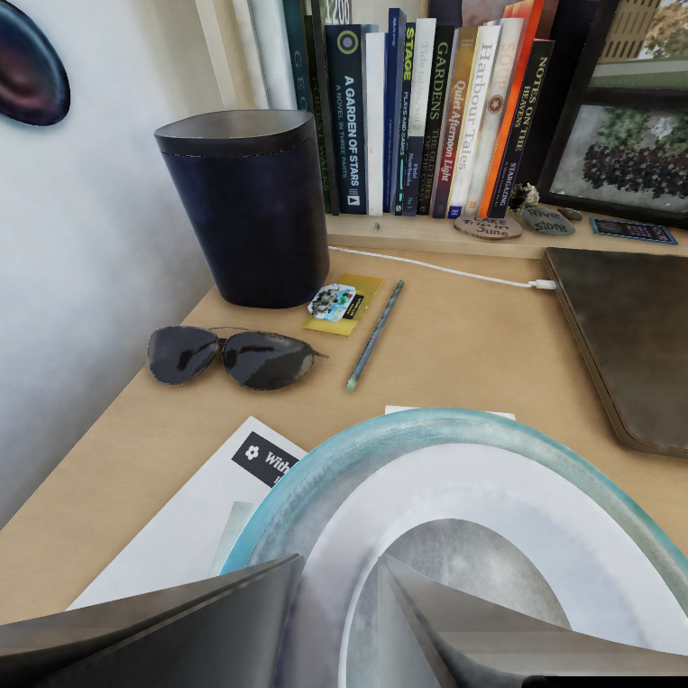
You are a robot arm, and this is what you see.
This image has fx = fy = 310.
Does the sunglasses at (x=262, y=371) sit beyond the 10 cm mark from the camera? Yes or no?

yes

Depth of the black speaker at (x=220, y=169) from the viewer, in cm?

The camera is 22.8 cm from the black speaker at (x=220, y=169).

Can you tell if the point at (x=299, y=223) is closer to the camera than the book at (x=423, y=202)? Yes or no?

yes

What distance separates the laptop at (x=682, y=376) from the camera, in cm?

The depth is 21.7 cm.

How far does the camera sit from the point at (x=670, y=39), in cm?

It's roughly 26.6 cm from the lens.

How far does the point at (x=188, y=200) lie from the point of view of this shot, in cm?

Roughly 25.8 cm.

